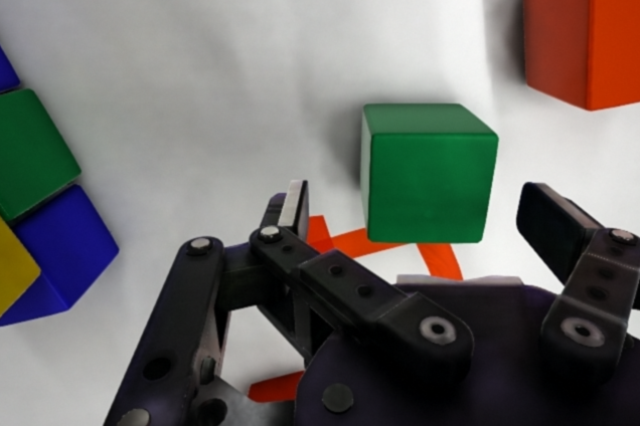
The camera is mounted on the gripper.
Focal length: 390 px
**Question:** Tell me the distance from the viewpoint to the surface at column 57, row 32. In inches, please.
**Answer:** 7.2

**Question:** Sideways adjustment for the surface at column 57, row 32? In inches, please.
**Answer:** 6.4 left

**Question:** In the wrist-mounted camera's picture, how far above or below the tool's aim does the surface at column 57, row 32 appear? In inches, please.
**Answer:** 2.4 up

